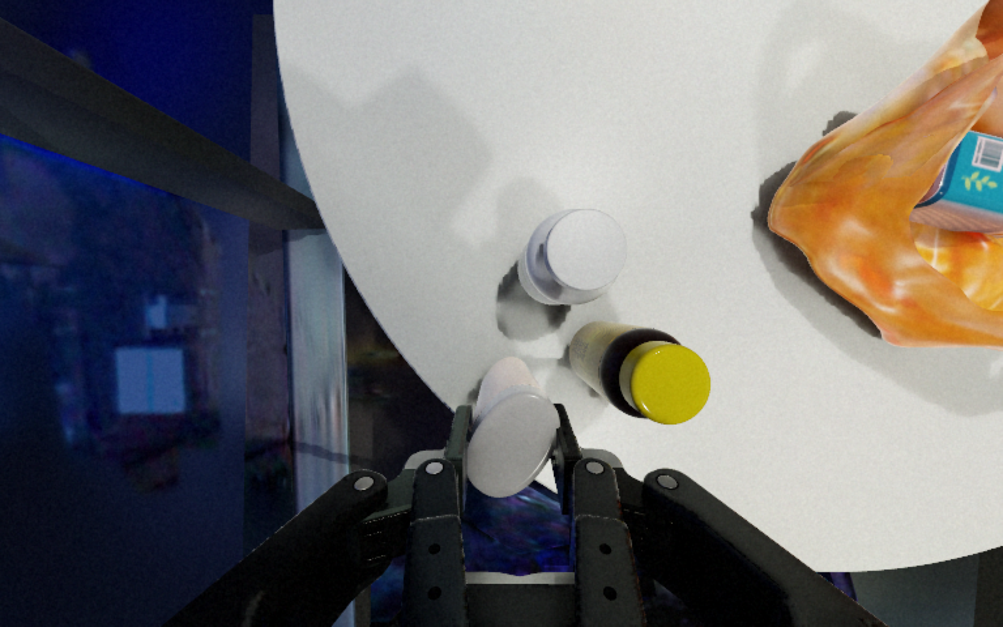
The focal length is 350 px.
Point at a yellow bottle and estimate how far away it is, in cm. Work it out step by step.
Location: (606, 353)
Edges: (601, 395), (635, 325)
Size in pixels = sqrt((635 - 601)**2 + (395 - 325)**2) = 78 px
Actual size ~ 4.4 cm
Depth = focal length * actual size / size in pixels = 350 * 4.4 / 78 = 19.7 cm
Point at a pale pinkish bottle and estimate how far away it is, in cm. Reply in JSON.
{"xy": [517, 378], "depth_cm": 15.5}
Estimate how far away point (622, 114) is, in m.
0.270
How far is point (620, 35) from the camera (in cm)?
26.8
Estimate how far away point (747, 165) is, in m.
0.274
